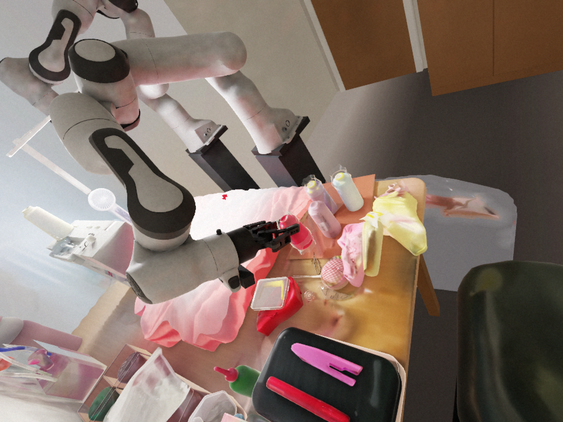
Straight-line distance, the red cylinder at [308, 244] to the clear organiser at [37, 370]: 0.769m.
A straight line from point [155, 273] to the white packet at [153, 387] would be 0.303m long.
When point [167, 196] and the yellow cloth at [400, 220] are compared by camera distance, the farther is the yellow cloth at [400, 220].
The picture puts point [363, 410] at a depth of 0.369m.
The red cylinder at [308, 244] is at a depth of 0.689m.
The distance from the camera to the clear organiser at [37, 370] is 0.777m.
Of the white packet at [153, 387] and point [250, 194], the one with the larger depth is point [250, 194].
